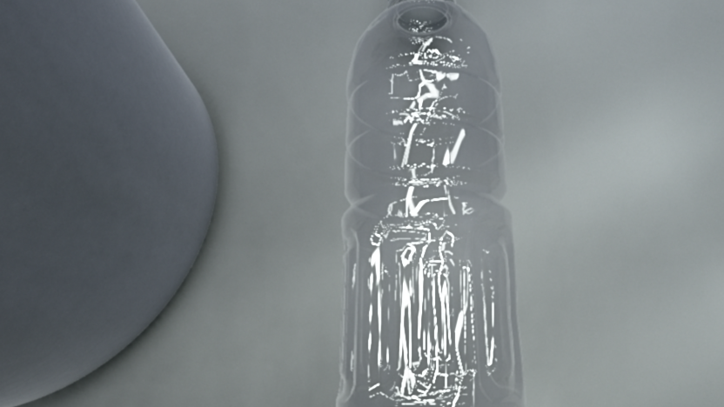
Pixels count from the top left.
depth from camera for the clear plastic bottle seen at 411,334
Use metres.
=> That's 0.127 m.
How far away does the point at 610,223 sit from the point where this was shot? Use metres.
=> About 0.191 m from the camera.
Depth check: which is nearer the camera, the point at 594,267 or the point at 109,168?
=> The point at 109,168.
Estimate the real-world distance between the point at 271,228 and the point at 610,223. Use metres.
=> About 0.160 m apart.
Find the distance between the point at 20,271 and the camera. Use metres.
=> Maybe 0.122 m.
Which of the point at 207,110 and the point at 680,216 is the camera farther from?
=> The point at 207,110 is more distant.
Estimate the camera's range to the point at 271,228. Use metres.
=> Estimated at 0.212 m.
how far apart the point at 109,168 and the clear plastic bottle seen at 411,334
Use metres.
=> I get 0.101 m.
